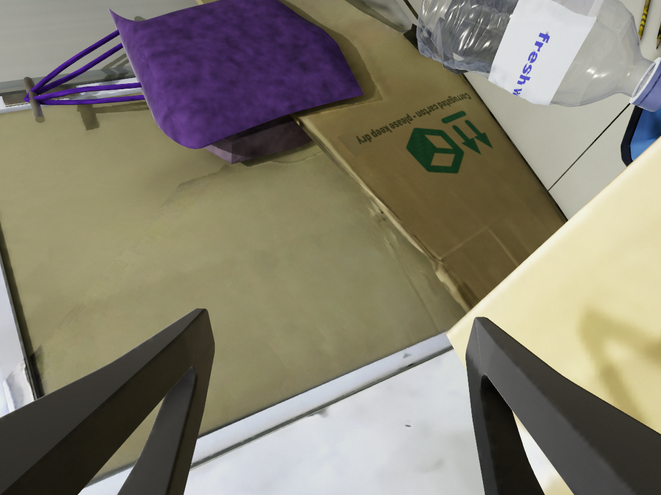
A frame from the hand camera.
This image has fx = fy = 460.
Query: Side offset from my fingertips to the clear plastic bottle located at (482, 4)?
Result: Looks like 9.0cm right.
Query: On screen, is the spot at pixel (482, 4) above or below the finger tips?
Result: In the photo, the spot at pixel (482, 4) is above the finger tips.
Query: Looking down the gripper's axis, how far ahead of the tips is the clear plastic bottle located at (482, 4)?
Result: Close to 28.9cm.
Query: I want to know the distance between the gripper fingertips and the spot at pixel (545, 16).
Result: 30.4cm.
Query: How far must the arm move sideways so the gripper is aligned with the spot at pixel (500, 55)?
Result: My estimate is 10.9cm right.
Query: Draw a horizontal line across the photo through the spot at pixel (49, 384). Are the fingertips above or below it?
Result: In the photo, the fingertips are above the spot at pixel (49, 384).
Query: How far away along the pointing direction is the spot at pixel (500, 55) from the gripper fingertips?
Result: About 28.8cm, forward only.
